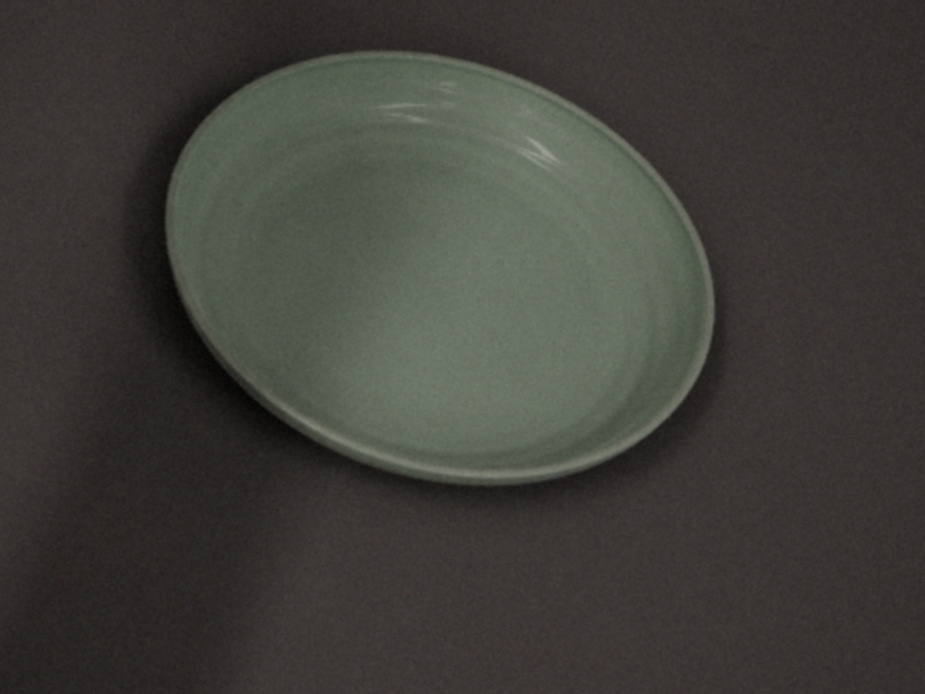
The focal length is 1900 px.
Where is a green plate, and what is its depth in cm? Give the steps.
Position in the image: (556, 249)
Opposite edges: (170, 179), (704, 358)
Size in pixels = √((704 − 170)² + (358 − 179)²) = 563 px
True size ≈ 20.0 cm
Distance = focal length × true size ÷ size in pixels = 1900 × 20.0 ÷ 563 = 67.5 cm
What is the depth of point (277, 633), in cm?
59.5
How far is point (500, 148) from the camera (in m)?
0.740
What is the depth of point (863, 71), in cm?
82.9
